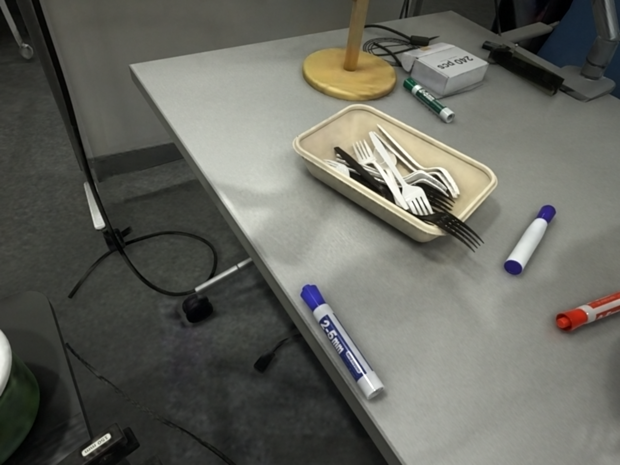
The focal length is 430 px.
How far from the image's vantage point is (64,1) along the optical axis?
1.066m

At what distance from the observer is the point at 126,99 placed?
4.320ft

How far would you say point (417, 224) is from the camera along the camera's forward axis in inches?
17.56

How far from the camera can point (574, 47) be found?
1185mm

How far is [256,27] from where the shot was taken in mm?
1393

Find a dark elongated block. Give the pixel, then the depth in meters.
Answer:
[534,75], 0.786 meters

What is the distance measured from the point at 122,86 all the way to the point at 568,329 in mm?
1303

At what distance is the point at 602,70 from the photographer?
2.610 feet

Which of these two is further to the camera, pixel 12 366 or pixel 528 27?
pixel 528 27

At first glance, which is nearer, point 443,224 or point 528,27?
point 443,224

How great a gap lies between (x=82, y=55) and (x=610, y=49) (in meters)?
1.240

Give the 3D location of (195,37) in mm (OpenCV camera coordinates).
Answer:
(-350, -597, 1304)

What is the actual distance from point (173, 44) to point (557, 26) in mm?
1110

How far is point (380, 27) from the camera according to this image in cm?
87.1

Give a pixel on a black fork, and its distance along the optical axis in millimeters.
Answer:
[448, 217], 447 millimeters

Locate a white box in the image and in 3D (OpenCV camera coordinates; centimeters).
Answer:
[453,70], at (24.6, -27.6, 73.1)

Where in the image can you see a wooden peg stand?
(345, 65)

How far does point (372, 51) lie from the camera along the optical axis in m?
0.830

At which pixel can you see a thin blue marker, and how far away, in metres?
(334, 333), 0.385 metres

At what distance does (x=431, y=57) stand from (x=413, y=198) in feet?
1.248

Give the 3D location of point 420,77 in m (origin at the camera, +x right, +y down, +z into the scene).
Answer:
(0.195, -0.274, 0.757)

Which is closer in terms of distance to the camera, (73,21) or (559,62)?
(73,21)
